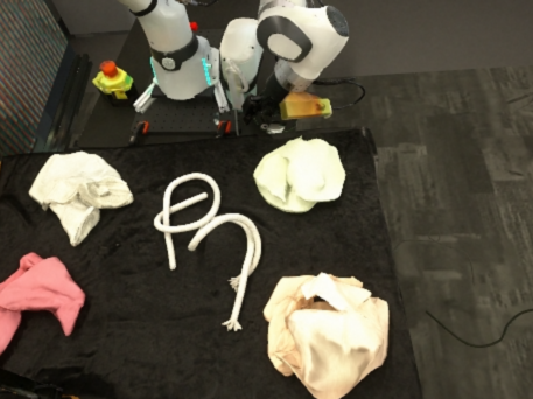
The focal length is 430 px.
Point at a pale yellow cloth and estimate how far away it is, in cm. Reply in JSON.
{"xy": [306, 169], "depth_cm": 82.4}
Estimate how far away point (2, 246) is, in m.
0.886
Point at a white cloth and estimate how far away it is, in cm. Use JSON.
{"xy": [71, 181], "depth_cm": 90.6}
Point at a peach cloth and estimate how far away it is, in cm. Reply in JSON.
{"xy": [352, 322], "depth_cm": 64.1}
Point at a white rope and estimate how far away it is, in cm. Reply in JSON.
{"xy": [216, 204], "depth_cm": 87.4}
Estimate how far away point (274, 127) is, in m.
1.124
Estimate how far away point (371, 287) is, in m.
0.766
